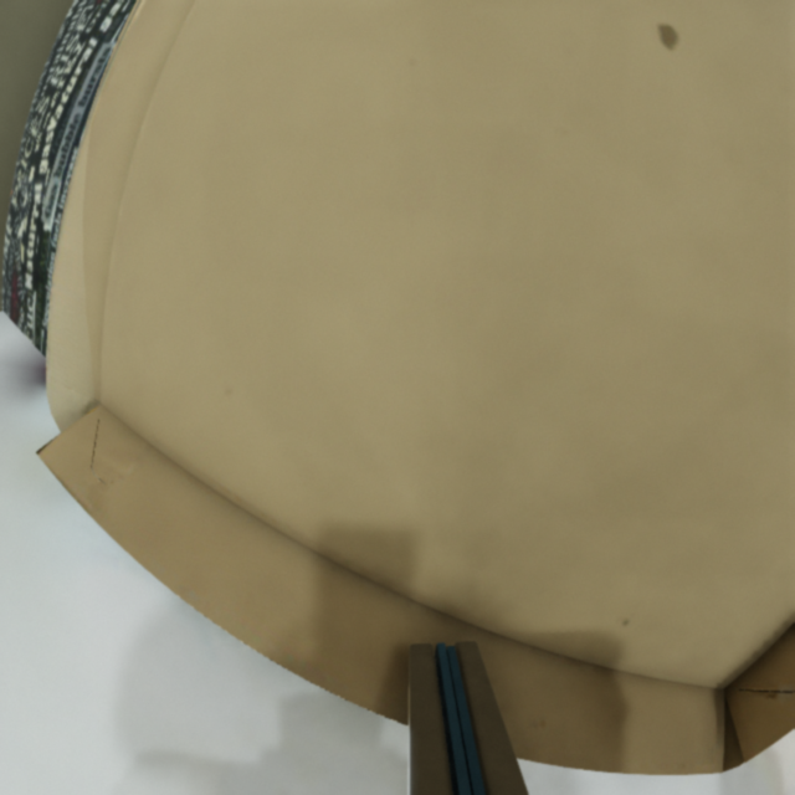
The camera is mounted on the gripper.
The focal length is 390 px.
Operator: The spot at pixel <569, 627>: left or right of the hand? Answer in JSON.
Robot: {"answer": "right"}
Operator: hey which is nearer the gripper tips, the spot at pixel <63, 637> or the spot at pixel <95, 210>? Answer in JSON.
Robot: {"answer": "spot at pixel <63, 637>"}
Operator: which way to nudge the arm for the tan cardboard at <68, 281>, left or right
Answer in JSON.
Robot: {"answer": "left"}
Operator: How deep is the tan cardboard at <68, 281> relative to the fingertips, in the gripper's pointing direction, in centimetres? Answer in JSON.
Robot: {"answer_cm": 4.4}
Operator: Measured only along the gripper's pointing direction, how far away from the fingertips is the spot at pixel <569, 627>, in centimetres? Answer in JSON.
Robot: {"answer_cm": 1.3}
